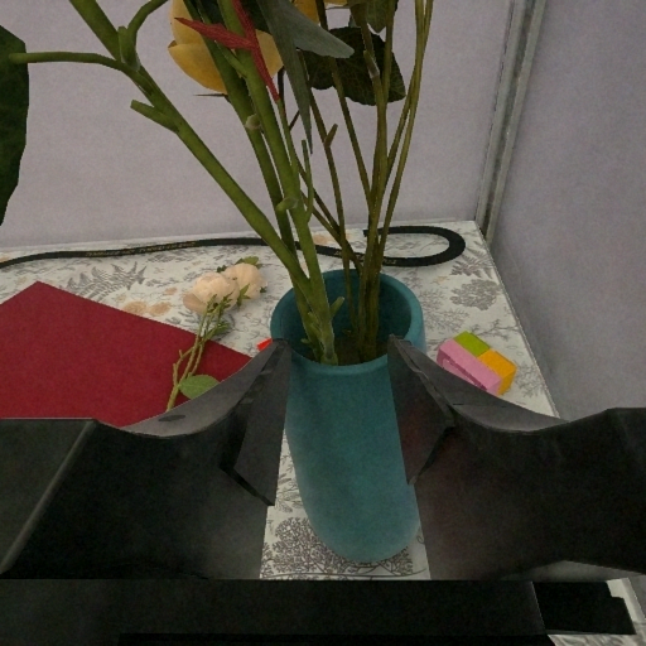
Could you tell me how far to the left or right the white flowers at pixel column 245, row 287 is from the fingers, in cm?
10.7 centimeters left.
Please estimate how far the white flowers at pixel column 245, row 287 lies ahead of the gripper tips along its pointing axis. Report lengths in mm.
249 millimeters in the pointing direction.
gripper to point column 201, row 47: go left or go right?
Pretty sure it's left.
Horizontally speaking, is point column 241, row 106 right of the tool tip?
Nope.
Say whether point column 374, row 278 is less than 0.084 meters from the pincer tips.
Yep.
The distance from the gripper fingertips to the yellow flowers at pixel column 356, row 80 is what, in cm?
My estimate: 11.7 centimeters.
